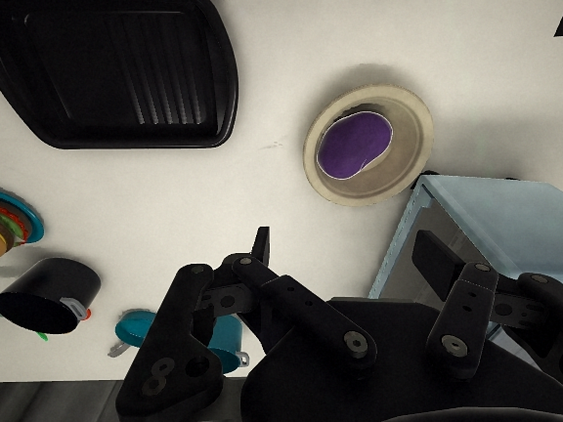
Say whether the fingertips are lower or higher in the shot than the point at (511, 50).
lower

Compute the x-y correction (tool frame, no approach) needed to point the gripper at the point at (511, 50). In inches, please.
8.4 in right, 5.2 in up

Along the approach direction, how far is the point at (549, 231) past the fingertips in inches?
3.6 in

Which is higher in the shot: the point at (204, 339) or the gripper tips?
the gripper tips

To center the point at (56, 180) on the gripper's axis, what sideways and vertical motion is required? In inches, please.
14.5 in left, 0.9 in down

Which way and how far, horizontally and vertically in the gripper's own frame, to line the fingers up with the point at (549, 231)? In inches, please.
8.9 in right, 1.6 in down

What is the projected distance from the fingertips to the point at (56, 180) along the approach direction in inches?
8.2 in

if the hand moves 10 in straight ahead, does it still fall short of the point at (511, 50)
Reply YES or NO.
NO

